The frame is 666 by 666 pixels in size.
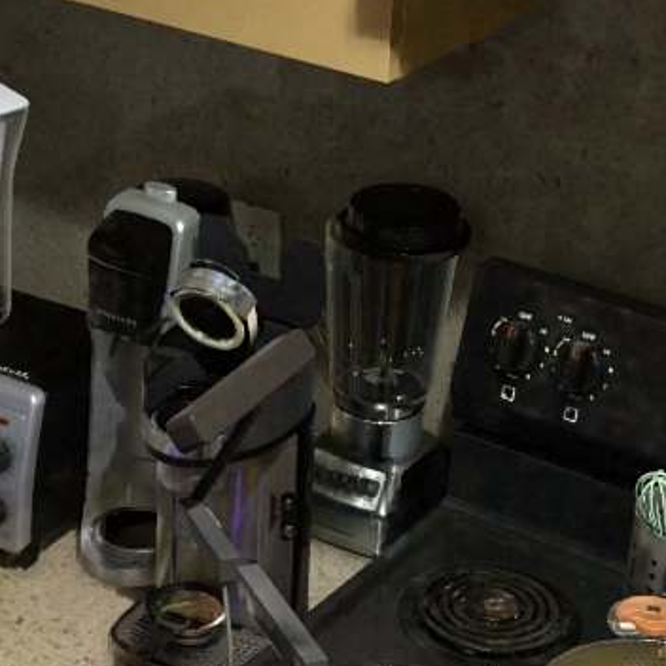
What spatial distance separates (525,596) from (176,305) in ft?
1.591

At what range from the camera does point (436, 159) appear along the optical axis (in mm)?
2350

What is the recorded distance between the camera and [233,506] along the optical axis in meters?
2.118

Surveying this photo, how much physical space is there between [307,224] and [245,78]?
0.184 metres

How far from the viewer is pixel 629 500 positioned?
87.58 inches

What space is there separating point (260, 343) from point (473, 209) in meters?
0.346

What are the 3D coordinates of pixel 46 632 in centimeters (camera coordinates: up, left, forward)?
(-30.8, 29.4, 217.8)

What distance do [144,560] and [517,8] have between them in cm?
69.8

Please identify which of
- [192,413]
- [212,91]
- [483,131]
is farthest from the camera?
[212,91]

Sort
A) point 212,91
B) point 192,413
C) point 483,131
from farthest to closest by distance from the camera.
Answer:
1. point 212,91
2. point 483,131
3. point 192,413

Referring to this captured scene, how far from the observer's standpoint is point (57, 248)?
2.717 meters

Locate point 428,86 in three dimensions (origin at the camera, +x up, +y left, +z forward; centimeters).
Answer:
(27.0, -10.5, 232.1)

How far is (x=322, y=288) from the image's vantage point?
2.066 metres

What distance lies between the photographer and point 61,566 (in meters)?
2.290

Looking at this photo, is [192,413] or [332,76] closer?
[192,413]

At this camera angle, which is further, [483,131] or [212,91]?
[212,91]

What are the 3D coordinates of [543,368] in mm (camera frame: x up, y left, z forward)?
(-36, -219, 2213)

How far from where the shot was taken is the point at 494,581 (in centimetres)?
220.5

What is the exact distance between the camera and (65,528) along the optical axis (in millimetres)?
2359

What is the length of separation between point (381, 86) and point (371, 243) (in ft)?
0.723

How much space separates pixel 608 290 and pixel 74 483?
61.1 centimetres

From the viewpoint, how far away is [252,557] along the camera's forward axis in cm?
213.4
